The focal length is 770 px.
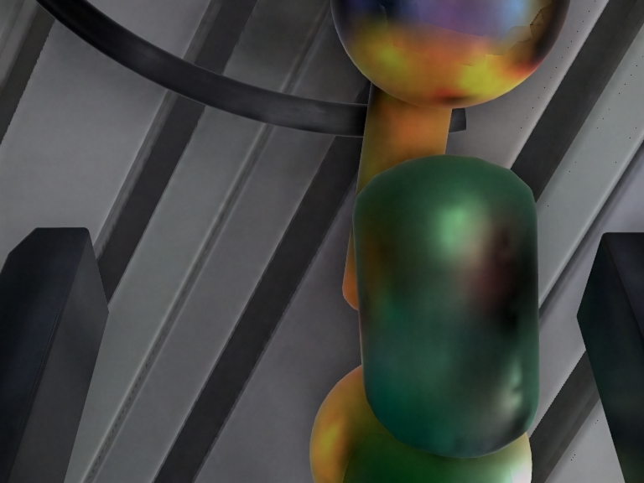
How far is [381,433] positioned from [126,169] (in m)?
0.065

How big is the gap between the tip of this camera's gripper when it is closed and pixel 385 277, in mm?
7

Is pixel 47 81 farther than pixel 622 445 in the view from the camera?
Yes

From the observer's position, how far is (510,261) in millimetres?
107

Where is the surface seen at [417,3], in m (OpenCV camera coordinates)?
(0.012, -0.031, 0.099)

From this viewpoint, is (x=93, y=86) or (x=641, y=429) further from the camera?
(x=93, y=86)

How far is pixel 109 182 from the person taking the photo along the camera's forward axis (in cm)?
13.8

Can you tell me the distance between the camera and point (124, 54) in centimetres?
12.2

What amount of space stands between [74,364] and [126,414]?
58 mm

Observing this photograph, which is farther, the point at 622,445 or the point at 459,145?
the point at 459,145

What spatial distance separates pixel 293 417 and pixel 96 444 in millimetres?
39

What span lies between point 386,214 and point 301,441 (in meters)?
0.060

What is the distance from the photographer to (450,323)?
0.349 feet

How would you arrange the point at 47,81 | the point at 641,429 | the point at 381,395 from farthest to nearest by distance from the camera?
1. the point at 47,81
2. the point at 381,395
3. the point at 641,429

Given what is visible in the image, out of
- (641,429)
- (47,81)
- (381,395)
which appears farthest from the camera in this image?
(47,81)

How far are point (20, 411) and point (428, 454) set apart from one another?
0.060 m

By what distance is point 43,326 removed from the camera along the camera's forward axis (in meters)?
0.087

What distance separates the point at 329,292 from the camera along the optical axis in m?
0.142

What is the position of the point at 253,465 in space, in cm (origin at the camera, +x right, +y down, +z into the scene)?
(-1.3, 4.4, 14.9)

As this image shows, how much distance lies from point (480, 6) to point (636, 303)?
0.137ft

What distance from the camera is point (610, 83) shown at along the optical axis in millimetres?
133

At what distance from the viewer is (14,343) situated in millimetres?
85

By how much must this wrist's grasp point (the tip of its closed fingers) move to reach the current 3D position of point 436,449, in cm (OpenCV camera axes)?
(1.3, 2.6, 0.6)

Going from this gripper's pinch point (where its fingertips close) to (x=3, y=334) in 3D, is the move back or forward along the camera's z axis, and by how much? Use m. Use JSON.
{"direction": "back", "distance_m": 0.020}

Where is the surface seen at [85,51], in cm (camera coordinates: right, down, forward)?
(-4.1, -3.3, 13.4)

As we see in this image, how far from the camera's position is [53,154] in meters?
0.138

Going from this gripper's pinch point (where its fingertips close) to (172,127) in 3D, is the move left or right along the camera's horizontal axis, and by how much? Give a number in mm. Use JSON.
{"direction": "left", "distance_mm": 32}
